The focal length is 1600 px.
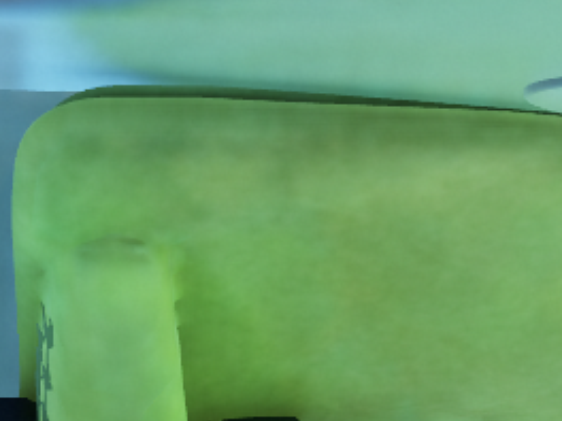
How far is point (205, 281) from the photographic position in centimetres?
11.0

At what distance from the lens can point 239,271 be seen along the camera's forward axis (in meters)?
0.11

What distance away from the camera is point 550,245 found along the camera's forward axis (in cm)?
11.0

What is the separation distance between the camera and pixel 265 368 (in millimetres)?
117

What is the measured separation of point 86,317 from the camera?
4.02 inches

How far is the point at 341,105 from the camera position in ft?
0.34

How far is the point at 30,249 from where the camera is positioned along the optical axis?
105 mm

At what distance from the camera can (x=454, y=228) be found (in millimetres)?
108

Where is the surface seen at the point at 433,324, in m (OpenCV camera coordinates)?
(0.011, 0.008, 0.115)

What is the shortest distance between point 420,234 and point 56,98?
8.6cm

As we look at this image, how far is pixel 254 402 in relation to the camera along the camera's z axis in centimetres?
12.0

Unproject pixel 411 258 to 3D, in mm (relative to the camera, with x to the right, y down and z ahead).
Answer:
(9, 3, 110)

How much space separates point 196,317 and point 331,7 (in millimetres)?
47

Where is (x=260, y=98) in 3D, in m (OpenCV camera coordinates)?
(-0.001, -0.007, 0.104)

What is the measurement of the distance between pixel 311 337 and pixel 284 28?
4.2cm
